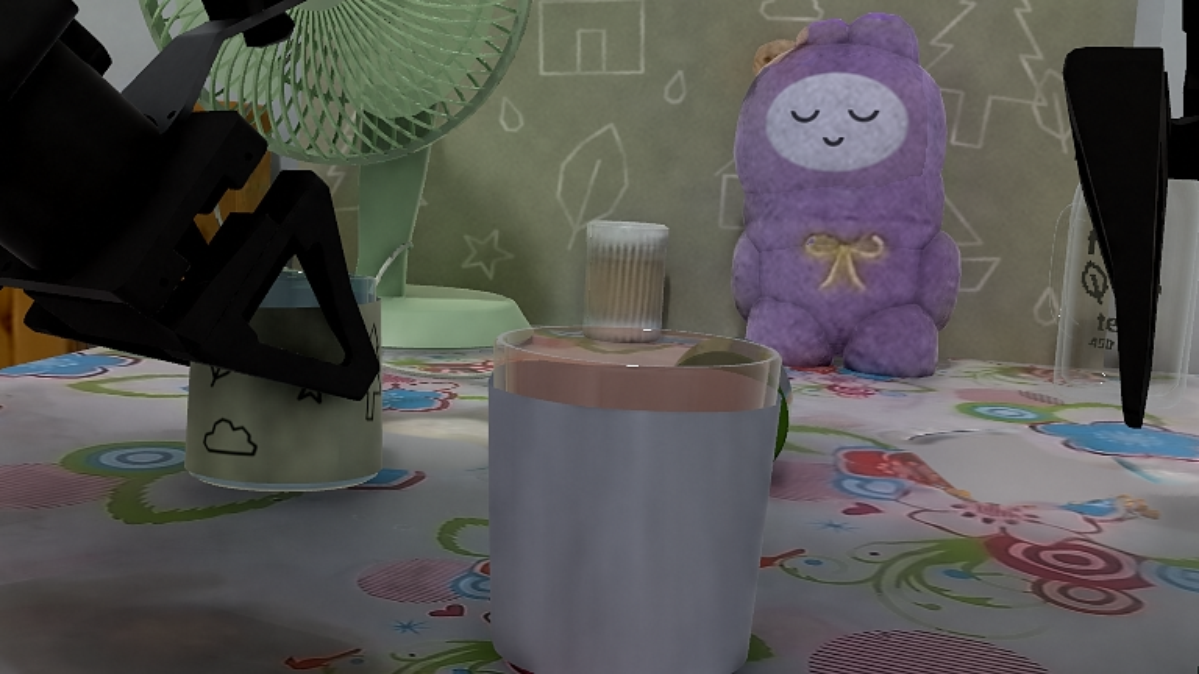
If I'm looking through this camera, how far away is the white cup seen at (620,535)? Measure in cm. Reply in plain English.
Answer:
The distance between the lens and the white cup seen at (620,535) is 28.9 centimeters.
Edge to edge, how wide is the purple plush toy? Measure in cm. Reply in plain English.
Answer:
The real-world width of the purple plush toy is close to 12.3 centimeters.
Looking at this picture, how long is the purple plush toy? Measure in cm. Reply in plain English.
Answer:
The longest visible dimension of the purple plush toy is 21.2 centimeters.
